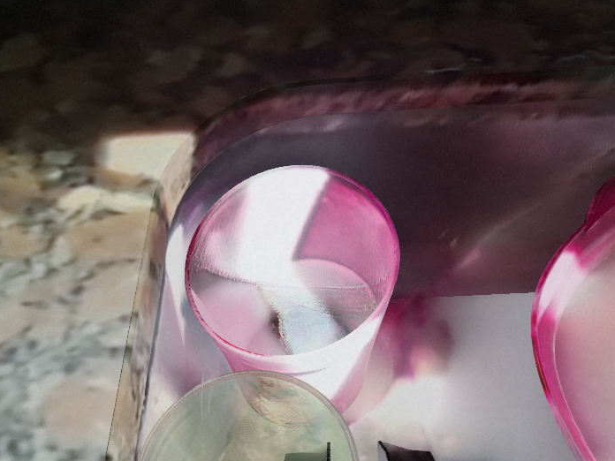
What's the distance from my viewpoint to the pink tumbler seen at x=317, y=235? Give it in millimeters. Looks like 312 millimeters.
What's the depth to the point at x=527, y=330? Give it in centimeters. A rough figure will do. It's 35 centimeters away.
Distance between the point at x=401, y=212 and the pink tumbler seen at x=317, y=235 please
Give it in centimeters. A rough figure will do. My estimate is 5 centimeters.
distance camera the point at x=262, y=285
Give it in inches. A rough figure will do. Its depth is about 13 inches.
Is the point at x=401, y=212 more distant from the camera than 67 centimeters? nope
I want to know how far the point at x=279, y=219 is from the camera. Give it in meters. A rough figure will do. The camera is 0.31 meters from the point at x=279, y=219.
